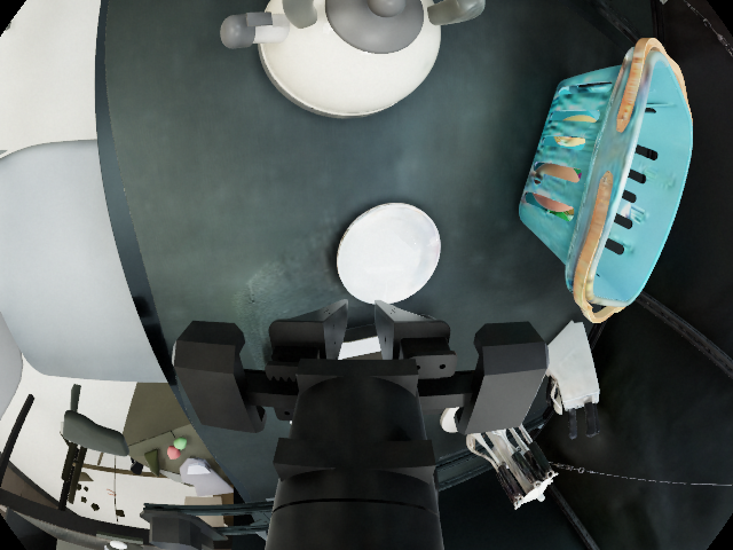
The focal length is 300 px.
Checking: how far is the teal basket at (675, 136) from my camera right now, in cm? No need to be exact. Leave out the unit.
19
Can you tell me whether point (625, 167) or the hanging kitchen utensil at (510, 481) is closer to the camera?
point (625, 167)
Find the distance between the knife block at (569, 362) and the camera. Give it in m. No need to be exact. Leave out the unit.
0.41
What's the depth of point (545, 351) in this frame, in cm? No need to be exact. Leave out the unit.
12
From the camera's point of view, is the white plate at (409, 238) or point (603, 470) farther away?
point (603, 470)
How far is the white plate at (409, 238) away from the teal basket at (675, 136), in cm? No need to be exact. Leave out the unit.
35
